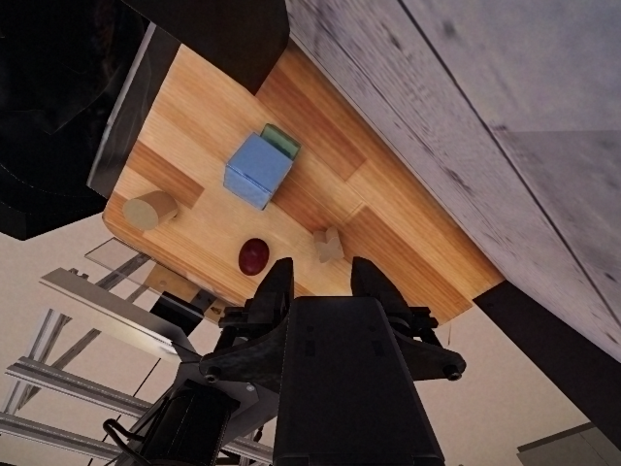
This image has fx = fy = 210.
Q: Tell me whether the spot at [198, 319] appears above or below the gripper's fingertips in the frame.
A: In the frame, the spot at [198, 319] is below the gripper's fingertips.
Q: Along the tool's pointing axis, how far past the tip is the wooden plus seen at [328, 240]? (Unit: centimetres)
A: 5.8 cm.
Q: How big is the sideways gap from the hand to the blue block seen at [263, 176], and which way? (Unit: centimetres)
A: It comes to 3.5 cm left.
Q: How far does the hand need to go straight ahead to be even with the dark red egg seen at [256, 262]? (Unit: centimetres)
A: 6.6 cm along the approach axis.
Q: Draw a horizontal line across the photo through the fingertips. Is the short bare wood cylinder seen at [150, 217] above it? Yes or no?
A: Yes.
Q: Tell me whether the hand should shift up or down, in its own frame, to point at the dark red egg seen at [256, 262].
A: In the tool frame, pointing straight at the dark red egg seen at [256, 262] requires the gripper to move down.
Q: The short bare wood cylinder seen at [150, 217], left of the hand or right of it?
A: It's left for the short bare wood cylinder seen at [150, 217].
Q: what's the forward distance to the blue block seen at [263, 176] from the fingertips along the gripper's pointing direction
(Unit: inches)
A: Roughly 0.3 in ahead of the tips.
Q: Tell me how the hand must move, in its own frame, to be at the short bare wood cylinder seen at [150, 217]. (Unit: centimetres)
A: The fingertips will meet the short bare wood cylinder seen at [150, 217] after a gripper-frame move of 14.5 cm left, 1.7 cm up and 5.1 cm forward.
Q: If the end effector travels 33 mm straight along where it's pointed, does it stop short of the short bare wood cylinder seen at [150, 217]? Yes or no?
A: yes
